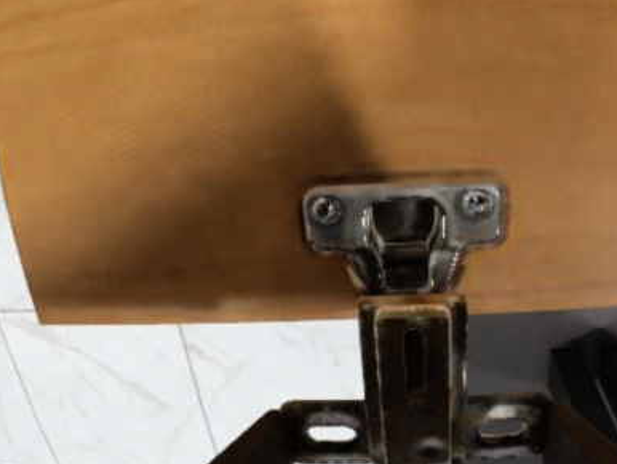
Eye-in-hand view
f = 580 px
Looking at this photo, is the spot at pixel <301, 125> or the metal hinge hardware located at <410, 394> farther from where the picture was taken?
spot at pixel <301, 125>

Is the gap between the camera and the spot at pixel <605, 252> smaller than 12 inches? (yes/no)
yes

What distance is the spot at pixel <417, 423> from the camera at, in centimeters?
9.3

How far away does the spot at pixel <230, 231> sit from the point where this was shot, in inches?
5.2

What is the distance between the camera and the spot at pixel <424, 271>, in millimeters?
131

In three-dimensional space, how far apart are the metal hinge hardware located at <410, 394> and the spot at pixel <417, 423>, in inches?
0.2

